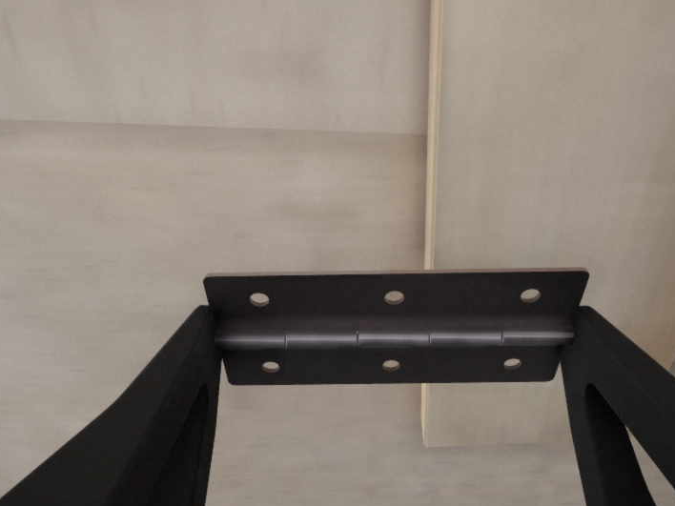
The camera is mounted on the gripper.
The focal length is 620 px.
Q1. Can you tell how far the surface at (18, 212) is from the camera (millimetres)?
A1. 183 mm or so.

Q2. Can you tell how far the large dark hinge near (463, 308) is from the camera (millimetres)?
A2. 120 mm or so.

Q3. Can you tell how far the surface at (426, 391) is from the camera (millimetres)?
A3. 221 mm or so.

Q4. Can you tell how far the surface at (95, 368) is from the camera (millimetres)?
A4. 235 mm or so.

